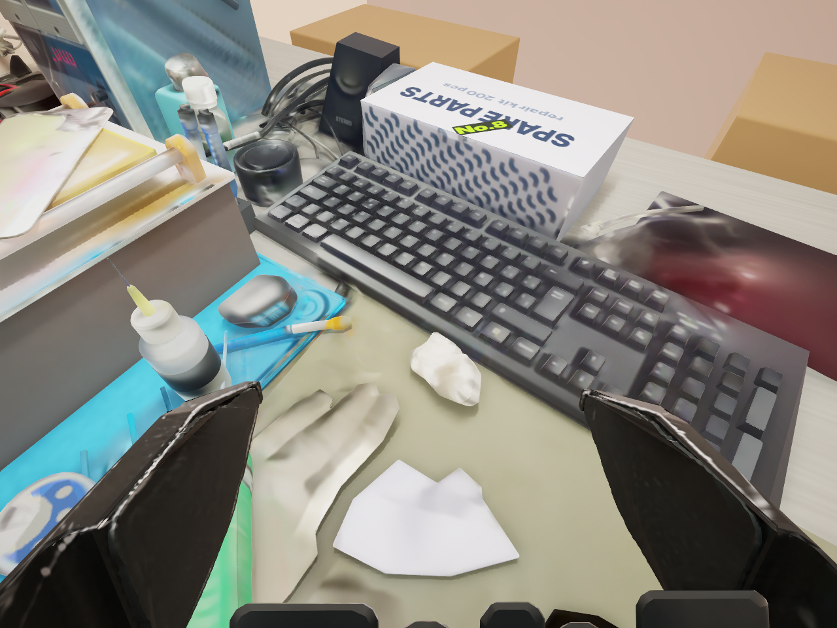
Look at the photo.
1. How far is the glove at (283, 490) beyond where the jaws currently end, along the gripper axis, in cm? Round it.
10 cm
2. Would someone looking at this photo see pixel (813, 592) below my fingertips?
yes
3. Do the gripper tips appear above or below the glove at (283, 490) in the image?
above
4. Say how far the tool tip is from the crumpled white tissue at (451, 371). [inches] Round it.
7 in
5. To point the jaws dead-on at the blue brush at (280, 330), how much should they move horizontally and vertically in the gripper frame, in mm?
left 103 mm, down 70 mm
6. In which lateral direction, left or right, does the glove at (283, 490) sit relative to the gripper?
left
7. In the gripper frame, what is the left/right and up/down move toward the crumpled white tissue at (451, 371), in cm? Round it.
right 2 cm, down 8 cm
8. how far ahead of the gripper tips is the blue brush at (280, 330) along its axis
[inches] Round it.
8 in
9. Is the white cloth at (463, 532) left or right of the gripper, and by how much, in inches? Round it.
right 1 in
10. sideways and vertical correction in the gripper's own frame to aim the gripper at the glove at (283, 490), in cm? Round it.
left 8 cm, down 13 cm
